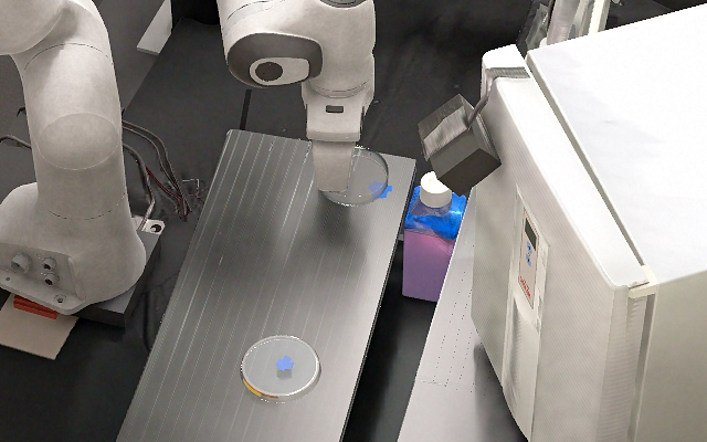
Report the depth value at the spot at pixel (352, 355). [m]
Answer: 2.75 m.
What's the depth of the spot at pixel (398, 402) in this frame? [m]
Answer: 2.90 m.
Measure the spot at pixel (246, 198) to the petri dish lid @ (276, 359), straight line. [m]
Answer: 0.27 m.
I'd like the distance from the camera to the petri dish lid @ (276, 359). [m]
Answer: 2.73 m.
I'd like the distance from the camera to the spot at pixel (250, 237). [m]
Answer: 2.87 m.
